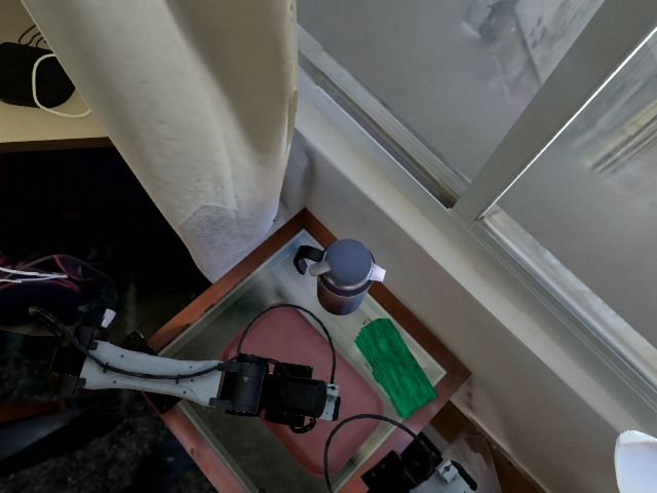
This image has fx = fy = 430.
Based on this photo, what's the distance between the point at 348,282 and the green cloth at 394,375 in m? Answer: roughly 0.335 m
Tell me whether the steel flask at 334,304 is closer to the camera than the point at 634,456. Return a boolean. Answer: false
Camera-to-point at 376,335 range in m? Answer: roughly 1.042 m
What's the camera depth reading for the green cloth at 394,375 in m? Answer: roughly 1.017 m
What is the depth separation between the point at 433,456 and the point at 348,282, the farther of the two in m? Answer: roughly 0.222 m
What is the Euclidean distance between the point at 177,226 and the steel flask at 334,304 in m? Answer: roughly 0.377 m
i need the depth for the point at 482,462
In m, please. Answer: roughly 1.294 m
So how far away from us is the point at 177,226 in this picture in m? Answer: roughly 0.769 m
